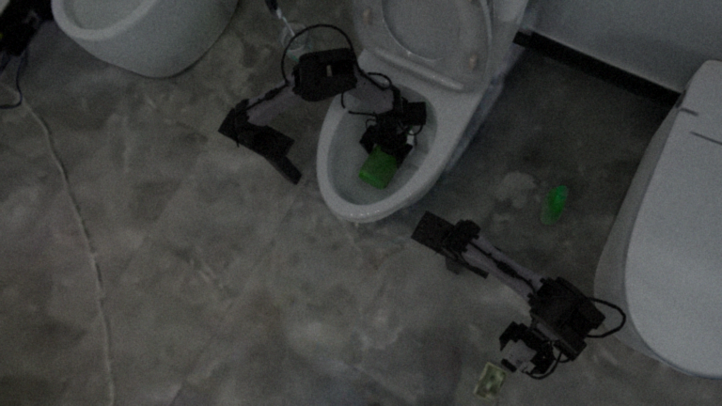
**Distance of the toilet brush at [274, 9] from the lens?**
183cm

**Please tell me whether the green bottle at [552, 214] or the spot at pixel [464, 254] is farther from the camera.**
The green bottle at [552, 214]

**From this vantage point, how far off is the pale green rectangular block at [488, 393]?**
170cm

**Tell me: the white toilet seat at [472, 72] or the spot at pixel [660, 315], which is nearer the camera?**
The spot at pixel [660, 315]

